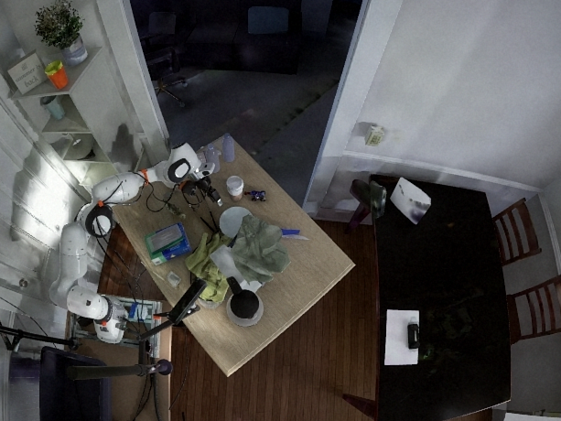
The photo places the grey green cloth at (250,260) at a depth of 4ft.
Measured from the camera, the office chair at (168,65) is 8ft away.
The depth of the bag box at (162,241) is 4ft.
The estimated depth of the kettle at (241,306) from the camera is 3ft.
The estimated distance from the sign at (30,69) to the bag box at (162,241) is 3ft.
Between the sign at (30,69) and point (35,297), the one that comes first in depth is the sign at (30,69).
The depth offset of point (462,262) relative to point (198,176) is 1ft.
Looking through the camera, point (455,24) is about 3ft away.
